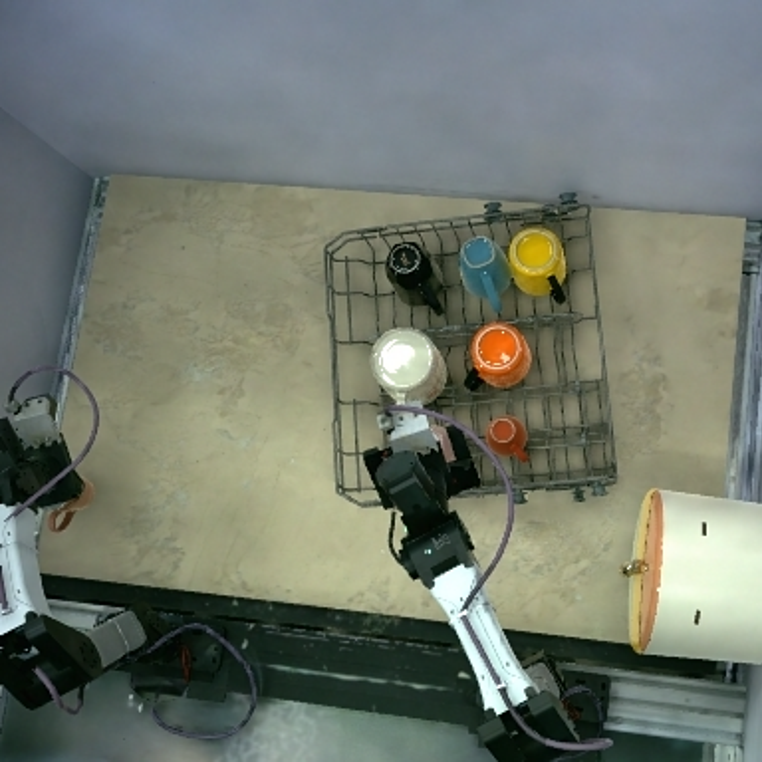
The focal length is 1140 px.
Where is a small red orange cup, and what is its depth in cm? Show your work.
Pixel: (503, 429)
Edge pixels: (486, 438), (527, 438)
Apparent size = 527 - 486 = 41 px
Real size ~ 6.6 cm
Depth = focal length * real size / apparent size = 1140 * 6.6 / 41 = 183.5 cm
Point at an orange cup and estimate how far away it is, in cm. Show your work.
Pixel: (499, 354)
Edge pixels: (494, 385), (508, 325)
Apparent size = sqrt((508 - 494)**2 + (385 - 325)**2) = 62 px
Real size ~ 10.3 cm
Depth = focal length * real size / apparent size = 1140 * 10.3 / 62 = 189.4 cm
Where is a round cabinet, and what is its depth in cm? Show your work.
Pixel: (691, 580)
Edge pixels: (695, 658), (710, 496)
Apparent size = sqrt((710 - 695)**2 + (658 - 496)**2) = 163 px
Real size ~ 22.2 cm
Depth = focal length * real size / apparent size = 1140 * 22.2 / 163 = 155.3 cm
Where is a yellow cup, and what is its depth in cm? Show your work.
Pixel: (538, 266)
Edge pixels: (536, 228), (539, 295)
Apparent size = sqrt((539 - 536)**2 + (295 - 228)**2) = 67 px
Real size ~ 11.1 cm
Depth = focal length * real size / apparent size = 1140 * 11.1 / 67 = 188.9 cm
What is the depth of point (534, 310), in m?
1.860
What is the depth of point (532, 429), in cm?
183.1
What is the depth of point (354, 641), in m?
1.787
